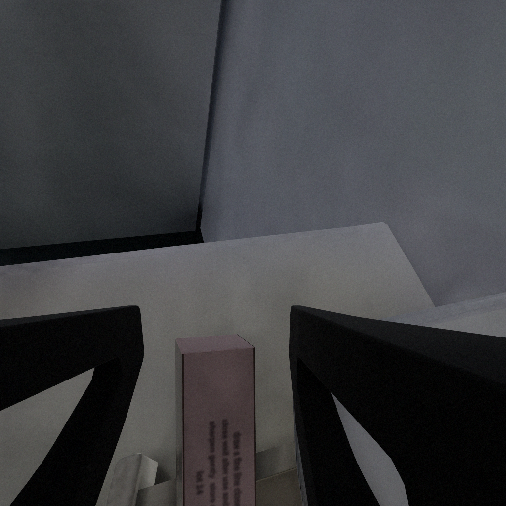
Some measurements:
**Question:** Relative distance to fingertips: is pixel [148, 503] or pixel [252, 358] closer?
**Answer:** pixel [252, 358]

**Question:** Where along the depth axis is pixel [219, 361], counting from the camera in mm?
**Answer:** 96

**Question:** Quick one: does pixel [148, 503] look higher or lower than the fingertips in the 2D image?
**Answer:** lower

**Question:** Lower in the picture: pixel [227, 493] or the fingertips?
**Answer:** pixel [227, 493]

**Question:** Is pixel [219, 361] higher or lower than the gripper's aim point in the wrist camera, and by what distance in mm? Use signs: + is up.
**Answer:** -12

